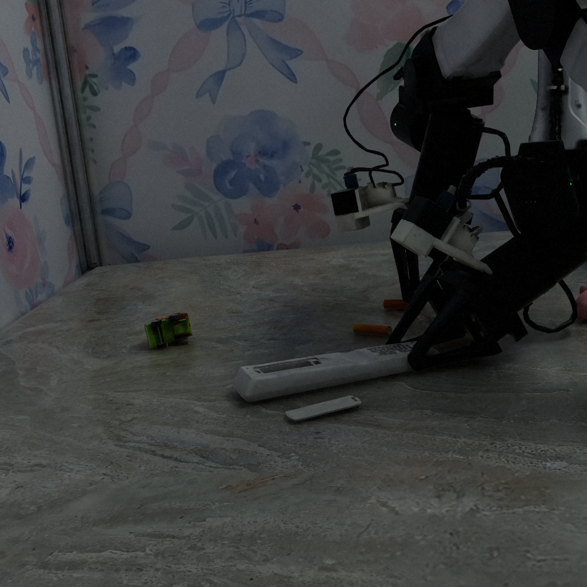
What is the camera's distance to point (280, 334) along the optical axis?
1171 millimetres

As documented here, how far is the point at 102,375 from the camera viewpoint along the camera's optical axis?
1088 mm

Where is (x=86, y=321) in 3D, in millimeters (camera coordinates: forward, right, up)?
(1333, -251, -34)

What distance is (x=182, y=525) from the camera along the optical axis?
71.9 cm

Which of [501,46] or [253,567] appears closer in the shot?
[253,567]

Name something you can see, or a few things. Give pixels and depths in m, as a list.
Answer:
- white remote control (281, 375): 0.949 m
- orange battery (370, 329): 1.125 m

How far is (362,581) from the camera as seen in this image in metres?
0.618

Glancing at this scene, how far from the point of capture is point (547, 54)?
0.894 m

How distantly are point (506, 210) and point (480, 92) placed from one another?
20.4 centimetres

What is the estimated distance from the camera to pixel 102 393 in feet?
3.376

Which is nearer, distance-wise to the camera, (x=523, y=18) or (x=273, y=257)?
(x=523, y=18)

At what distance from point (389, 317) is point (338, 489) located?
0.463m

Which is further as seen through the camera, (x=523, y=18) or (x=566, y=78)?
(x=566, y=78)

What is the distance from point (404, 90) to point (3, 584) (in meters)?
0.678

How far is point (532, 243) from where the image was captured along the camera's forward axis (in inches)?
39.39

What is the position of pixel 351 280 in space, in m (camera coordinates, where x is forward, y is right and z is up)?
(1.400, 0.074, 0.017)

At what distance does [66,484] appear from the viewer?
0.812 meters

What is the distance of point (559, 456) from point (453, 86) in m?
0.461
